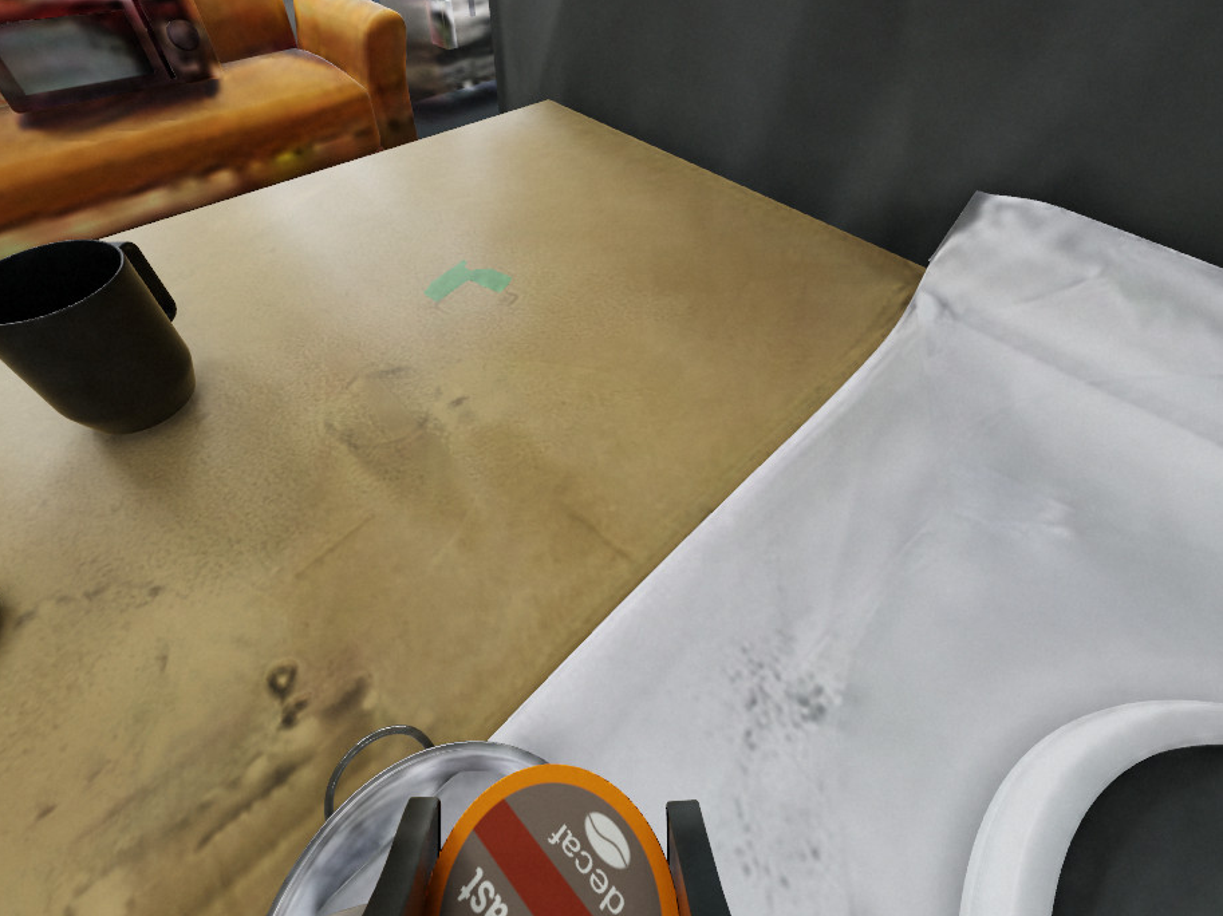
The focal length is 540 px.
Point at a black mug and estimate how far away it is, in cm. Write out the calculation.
Location: (123, 342)
Edges: (33, 389), (148, 263)
Size in pixels = √((148 - 33)² + (389 - 263)²) = 171 px
True size ≈ 10.9 cm
Depth = focal length × true size / size in pixels = 540 × 10.9 / 171 = 34.4 cm
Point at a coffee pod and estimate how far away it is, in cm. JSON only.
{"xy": [520, 915], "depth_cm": 10.5}
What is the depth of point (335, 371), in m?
0.41
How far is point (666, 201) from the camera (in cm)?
58.1
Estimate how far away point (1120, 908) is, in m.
0.20
